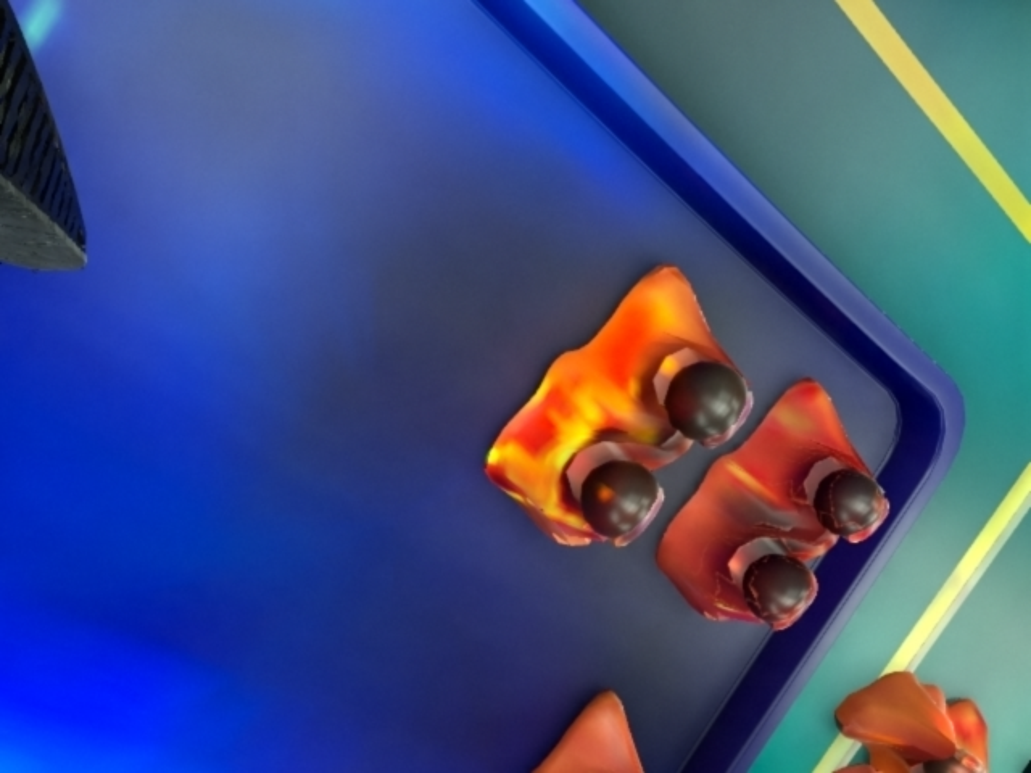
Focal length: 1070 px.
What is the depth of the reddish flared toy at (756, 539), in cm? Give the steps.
Physical size ≈ 6.9 cm
Opposite edges: (691, 605), (851, 444)
Size in the image = √((851 - 691)² + (605 - 444)²) = 227 px
Depth = focal length · physical size / size in the image = 1070 · 6.9 / 227 = 32.5 cm
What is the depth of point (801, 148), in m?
0.302
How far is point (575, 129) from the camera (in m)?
0.263
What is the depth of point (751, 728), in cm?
35.7
